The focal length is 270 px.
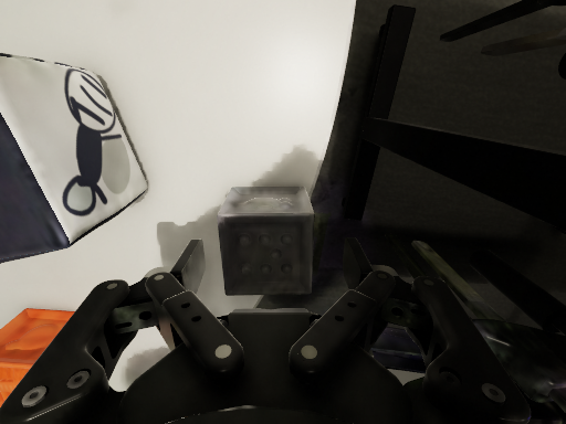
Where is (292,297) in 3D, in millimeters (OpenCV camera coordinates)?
(39, 359, 1146)

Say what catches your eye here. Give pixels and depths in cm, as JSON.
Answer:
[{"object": "grey building block", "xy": [264, 261], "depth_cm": 16.4}]

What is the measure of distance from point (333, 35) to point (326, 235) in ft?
2.98

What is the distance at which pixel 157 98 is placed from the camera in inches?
6.90

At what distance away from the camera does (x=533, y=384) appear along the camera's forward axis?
14.9cm

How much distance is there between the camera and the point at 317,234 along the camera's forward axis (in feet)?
3.40

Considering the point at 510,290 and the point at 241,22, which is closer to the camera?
the point at 241,22

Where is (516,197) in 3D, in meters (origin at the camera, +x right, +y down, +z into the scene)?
(0.241, -0.015, 0.282)

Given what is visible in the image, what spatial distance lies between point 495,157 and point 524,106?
82.3 cm

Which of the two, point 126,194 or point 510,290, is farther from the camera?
point 510,290

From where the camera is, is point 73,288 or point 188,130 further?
point 73,288

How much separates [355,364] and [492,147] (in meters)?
0.35

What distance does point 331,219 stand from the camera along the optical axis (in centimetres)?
101.5

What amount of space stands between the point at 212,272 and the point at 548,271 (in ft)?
4.80

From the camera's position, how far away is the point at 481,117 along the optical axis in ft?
2.92

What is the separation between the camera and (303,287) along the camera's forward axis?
6.68 inches

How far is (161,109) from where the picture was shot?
0.584ft

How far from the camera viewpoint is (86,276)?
0.23m
